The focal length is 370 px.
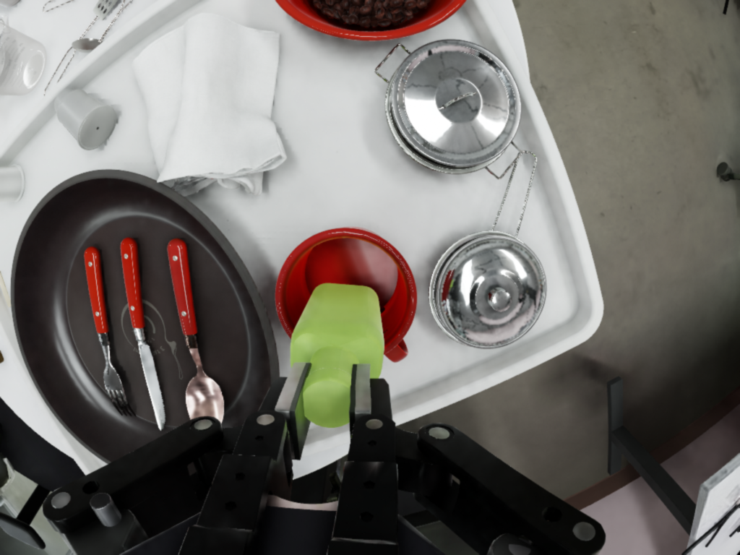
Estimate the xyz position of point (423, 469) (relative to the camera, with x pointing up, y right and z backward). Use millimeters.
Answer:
(-52, 15, -92)

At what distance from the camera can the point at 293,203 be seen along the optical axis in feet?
0.98

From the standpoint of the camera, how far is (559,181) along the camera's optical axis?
0.27 m

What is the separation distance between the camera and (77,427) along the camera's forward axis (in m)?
0.30

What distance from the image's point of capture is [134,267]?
295mm

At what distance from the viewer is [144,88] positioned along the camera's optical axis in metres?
0.25

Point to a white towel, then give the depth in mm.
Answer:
[183, 89], 219 mm

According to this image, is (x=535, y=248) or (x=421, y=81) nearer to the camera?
(x=421, y=81)

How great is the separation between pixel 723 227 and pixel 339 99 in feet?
5.43

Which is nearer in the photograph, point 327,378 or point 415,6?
point 327,378

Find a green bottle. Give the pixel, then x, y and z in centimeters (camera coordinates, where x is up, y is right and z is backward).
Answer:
(351, 314), at (-1.8, -0.9, -17.7)

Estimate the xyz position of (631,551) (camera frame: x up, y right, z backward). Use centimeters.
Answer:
(-104.5, 100.1, -89.1)

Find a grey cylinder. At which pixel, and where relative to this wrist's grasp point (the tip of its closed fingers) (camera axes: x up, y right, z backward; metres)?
(88,126), offset (0.176, -0.234, -0.097)

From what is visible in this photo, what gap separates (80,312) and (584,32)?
1.43m

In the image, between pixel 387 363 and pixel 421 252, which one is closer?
pixel 421 252

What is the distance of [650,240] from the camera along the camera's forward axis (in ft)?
3.41

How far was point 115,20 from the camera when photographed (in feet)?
0.84

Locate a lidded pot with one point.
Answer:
(430,165)

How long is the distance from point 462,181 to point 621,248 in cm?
107.4

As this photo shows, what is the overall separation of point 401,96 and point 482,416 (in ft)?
3.86

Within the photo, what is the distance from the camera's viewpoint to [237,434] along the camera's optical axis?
0.10 metres
